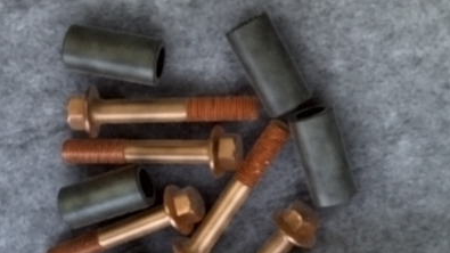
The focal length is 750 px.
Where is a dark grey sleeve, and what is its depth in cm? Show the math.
Location: (319, 155)
Endpoints: (308, 108), (338, 204)
Size in the image = √((338 - 308)² + (204 - 108)²) = 101 px
Actual size ≈ 3.9 cm
Distance = focal length × actual size / size in the image = 750 × 3.9 / 101 = 29.0 cm
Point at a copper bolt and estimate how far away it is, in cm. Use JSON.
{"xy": [188, 200], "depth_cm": 29.3}
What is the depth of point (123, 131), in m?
0.306
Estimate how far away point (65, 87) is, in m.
0.303
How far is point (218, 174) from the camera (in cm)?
28.8
